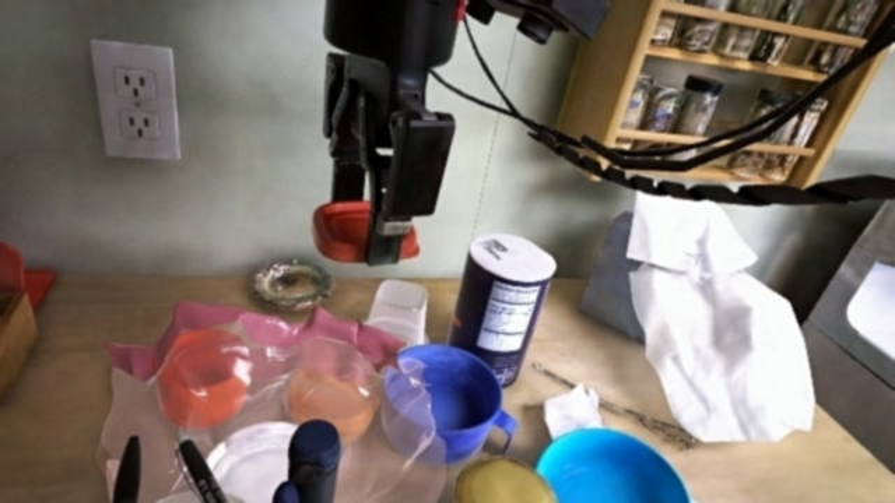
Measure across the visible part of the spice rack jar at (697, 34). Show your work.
Real size ≈ 4.0 cm
Edges: (675, 30), (714, 38)
Size in the image = √((714 - 675)² + (38 - 30)²) = 40 px
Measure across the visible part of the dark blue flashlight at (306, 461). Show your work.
Real size ≈ 2.6 cm
Edges: (288, 459), (338, 466)
Size in the image = √((338 - 288)² + (466 - 459)²) = 50 px
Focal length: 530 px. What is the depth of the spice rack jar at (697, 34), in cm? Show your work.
Distance = focal length · real size / size in the image = 530 · 4.0 / 40 = 53.0 cm
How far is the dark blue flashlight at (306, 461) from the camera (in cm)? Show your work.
Distance = focal length · real size / size in the image = 530 · 2.6 / 50 = 27.6 cm
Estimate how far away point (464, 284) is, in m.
0.51
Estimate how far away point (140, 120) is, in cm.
52.4
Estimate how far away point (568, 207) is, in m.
0.73
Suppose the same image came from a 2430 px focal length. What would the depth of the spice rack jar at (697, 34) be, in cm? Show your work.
Distance = focal length · real size / size in the image = 2430 · 4.0 / 40 = 243.0 cm
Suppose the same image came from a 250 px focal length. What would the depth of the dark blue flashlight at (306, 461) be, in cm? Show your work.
Distance = focal length · real size / size in the image = 250 · 2.6 / 50 = 13.0 cm
